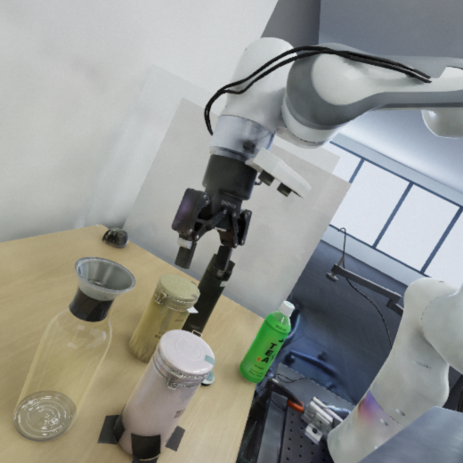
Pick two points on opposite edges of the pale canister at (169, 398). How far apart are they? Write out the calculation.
Actual size ≈ 8.5 cm
Edge pixels: (138, 382), (186, 408)
Size in pixels = √((186 − 138)² + (408 − 382)²) = 55 px
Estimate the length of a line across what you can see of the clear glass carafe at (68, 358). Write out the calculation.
Actual size ≈ 8.6 cm
Edge pixels: (38, 346), (98, 371)
Size in pixels = √((98 − 38)² + (371 − 346)²) = 65 px
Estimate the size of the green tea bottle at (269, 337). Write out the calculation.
Actual size ≈ 18.1 cm
Edge pixels: (246, 379), (283, 314)
Size in pixels = √((283 − 246)² + (379 − 314)²) = 75 px
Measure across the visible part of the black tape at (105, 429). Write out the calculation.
Actual size ≈ 4.5 cm
Edge pixels: (106, 443), (109, 414)
Size in pixels = √((109 − 106)² + (443 − 414)²) = 29 px
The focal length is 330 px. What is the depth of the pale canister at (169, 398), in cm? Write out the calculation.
Distance = focal length × actual size / size in pixels = 330 × 8.5 / 55 = 51.0 cm
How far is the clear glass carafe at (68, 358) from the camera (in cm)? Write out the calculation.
Distance = focal length × actual size / size in pixels = 330 × 8.6 / 65 = 43.7 cm
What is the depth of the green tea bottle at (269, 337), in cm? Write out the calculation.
Distance = focal length × actual size / size in pixels = 330 × 18.1 / 75 = 79.6 cm
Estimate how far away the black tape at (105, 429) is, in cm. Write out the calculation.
Distance = focal length × actual size / size in pixels = 330 × 4.5 / 29 = 51.2 cm
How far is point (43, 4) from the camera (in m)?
0.752
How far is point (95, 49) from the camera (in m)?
0.954
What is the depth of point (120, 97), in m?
1.159
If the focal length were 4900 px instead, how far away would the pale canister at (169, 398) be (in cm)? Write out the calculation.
Distance = focal length × actual size / size in pixels = 4900 × 8.5 / 55 = 757.3 cm
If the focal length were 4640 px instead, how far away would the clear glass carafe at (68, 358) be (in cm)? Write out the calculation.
Distance = focal length × actual size / size in pixels = 4640 × 8.6 / 65 = 613.9 cm
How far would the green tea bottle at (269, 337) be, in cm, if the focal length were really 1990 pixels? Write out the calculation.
Distance = focal length × actual size / size in pixels = 1990 × 18.1 / 75 = 480.3 cm
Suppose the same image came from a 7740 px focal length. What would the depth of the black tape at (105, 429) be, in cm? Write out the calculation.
Distance = focal length × actual size / size in pixels = 7740 × 4.5 / 29 = 1201.0 cm
